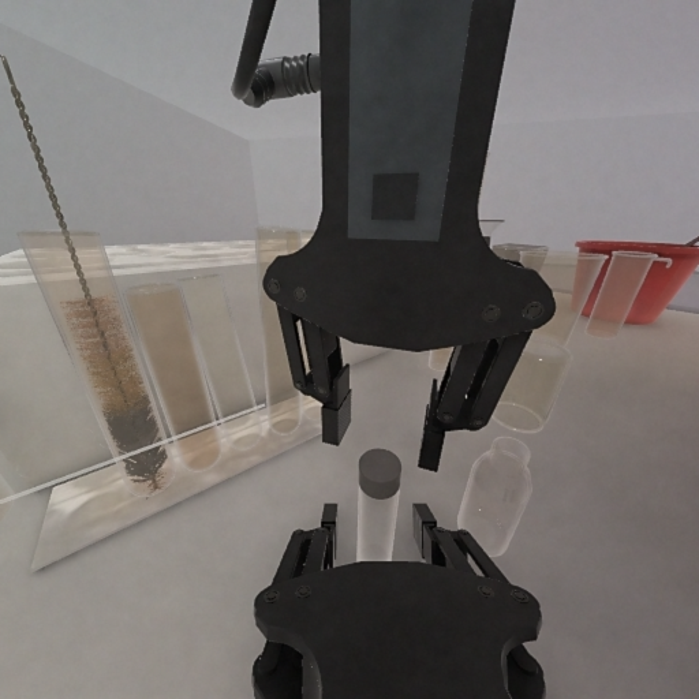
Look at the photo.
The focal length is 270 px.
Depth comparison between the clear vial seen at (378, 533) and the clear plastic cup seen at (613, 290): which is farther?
the clear plastic cup
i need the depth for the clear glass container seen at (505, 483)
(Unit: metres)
about 0.148 metres
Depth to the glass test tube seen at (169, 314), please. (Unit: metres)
about 0.165 metres
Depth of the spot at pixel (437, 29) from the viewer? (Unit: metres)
about 0.059 metres
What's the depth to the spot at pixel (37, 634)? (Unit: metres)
about 0.137 metres
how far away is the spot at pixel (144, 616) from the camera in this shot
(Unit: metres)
about 0.144 metres
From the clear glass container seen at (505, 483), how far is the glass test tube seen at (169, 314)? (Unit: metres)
about 0.214 metres
